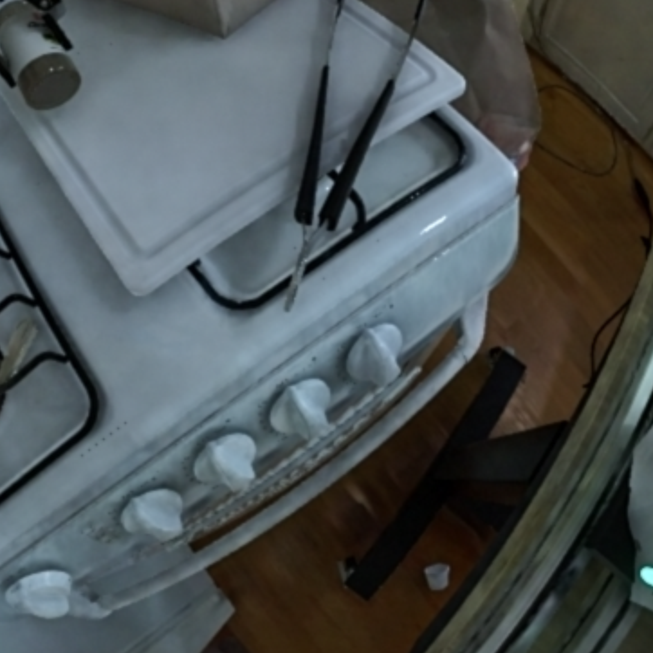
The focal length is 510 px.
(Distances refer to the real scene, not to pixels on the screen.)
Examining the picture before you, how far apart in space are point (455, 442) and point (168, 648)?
706 millimetres

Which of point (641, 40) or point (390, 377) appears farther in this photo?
point (641, 40)

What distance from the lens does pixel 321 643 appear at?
1.086 metres

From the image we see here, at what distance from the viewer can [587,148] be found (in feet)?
4.792

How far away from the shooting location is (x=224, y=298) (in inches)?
13.63

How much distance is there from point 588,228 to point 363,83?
1.281m

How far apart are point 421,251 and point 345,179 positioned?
0.092 m

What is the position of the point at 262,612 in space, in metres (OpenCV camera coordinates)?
(-0.137, 0.692, 1.107)

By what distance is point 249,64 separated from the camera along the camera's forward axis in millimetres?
359

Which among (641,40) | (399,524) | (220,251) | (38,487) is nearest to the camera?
(38,487)

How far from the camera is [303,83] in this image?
0.350 metres

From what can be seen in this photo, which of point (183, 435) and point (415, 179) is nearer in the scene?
point (183, 435)

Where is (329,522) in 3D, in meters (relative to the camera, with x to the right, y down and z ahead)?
(0.016, 0.464, 1.170)

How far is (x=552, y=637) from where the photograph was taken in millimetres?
345

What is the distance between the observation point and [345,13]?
1.236 feet

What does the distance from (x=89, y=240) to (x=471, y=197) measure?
0.289 meters

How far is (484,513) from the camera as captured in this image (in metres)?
1.095
